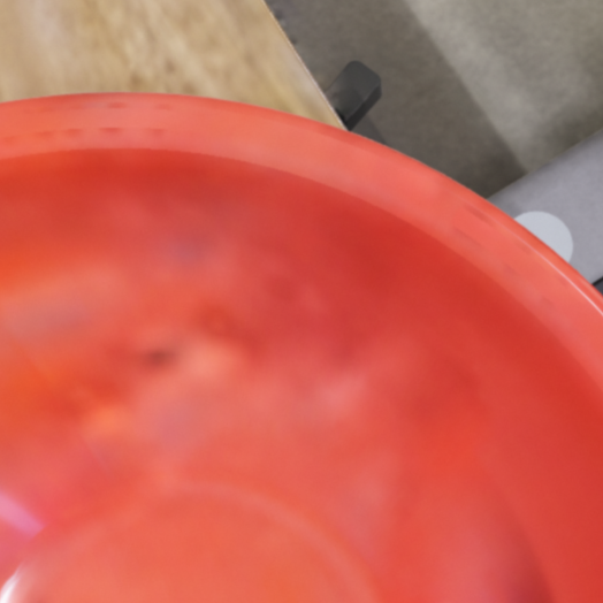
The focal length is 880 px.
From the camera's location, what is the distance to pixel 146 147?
0.381ft

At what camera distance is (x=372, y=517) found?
143 mm

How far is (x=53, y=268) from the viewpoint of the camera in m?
0.133

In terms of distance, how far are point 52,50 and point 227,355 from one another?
8.6 cm

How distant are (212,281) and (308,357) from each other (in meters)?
0.018

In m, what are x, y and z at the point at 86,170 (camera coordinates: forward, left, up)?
(0.120, 0.028, 0.017)

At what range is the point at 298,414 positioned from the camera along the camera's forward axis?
0.467 feet

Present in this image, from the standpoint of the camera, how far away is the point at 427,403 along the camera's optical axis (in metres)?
0.127

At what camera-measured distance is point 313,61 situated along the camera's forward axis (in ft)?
3.772

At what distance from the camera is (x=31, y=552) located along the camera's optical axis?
0.156 metres

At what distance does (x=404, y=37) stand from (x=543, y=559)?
109.5 centimetres

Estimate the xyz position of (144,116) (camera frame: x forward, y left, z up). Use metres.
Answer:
(0.115, 0.020, 0.024)

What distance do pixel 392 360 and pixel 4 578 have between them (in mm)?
78

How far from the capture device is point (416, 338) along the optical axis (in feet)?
0.400

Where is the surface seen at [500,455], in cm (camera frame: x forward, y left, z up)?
(12.0, -2.8, -2.1)

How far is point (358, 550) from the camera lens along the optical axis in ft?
0.482
